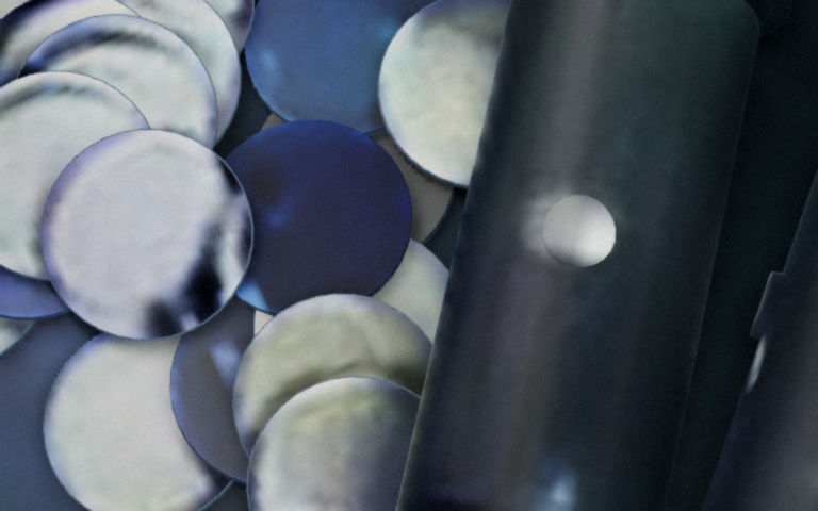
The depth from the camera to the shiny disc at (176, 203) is 55.8 cm.
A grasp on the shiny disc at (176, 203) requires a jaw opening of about 4.1 cm.
